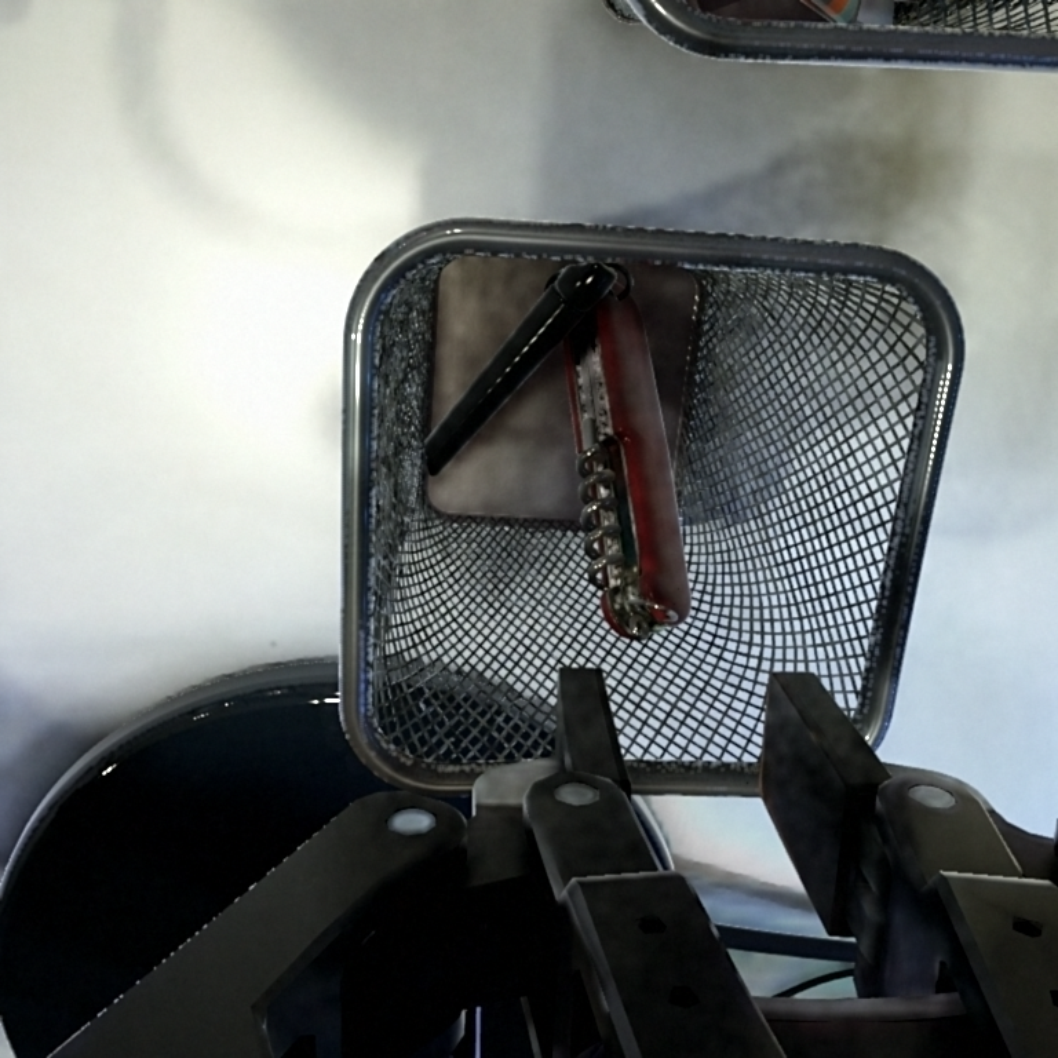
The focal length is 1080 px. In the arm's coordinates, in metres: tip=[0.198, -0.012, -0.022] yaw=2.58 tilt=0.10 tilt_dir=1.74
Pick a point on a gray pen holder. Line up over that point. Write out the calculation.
Gray pen holder: at (485, 261)
Spot straight below the gripper: (624, 602)
Gap right in the picture ≈ -0.025 m
Gap up in the picture ≈ 0.058 m
Picture right, in the arm's axes = (cos(yaw), sin(yaw)) = (cos(2.58), sin(2.58)) = (-0.846, 0.533)
Picture up, in the arm's axes = (-sin(yaw), cos(yaw)) = (-0.533, -0.846)
Move = gap right * picture right + gap up * picture up = -0.025 * (-0.846, 0.533) + 0.058 * (-0.533, -0.846) = (-0.010, -0.062) m
Goal = tip + move = (0.198, -0.012) + (-0.010, -0.062) = (0.188, -0.074) m
Length of the move = sqrt((-0.010)^2 + (-0.062)^2) = 0.063 m
Lined up already (within 0.02 m)? 0.063 >= 0.02, so no
